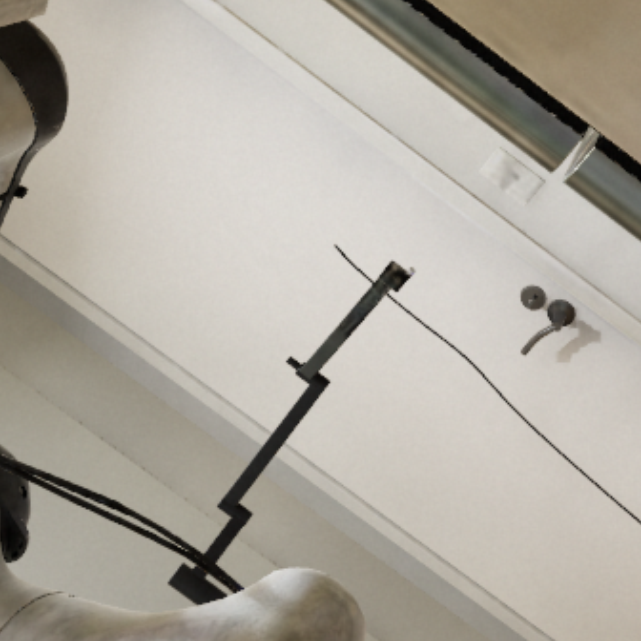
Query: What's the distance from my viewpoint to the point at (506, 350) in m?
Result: roughly 1.92 metres
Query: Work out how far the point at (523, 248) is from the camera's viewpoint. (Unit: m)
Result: roughly 1.75 metres
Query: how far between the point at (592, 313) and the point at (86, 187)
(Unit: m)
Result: roughly 1.28 metres
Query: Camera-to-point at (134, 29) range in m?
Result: roughly 1.90 metres
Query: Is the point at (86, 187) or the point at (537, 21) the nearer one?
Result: the point at (537, 21)
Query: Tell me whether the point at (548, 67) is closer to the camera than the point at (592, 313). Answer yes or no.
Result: yes
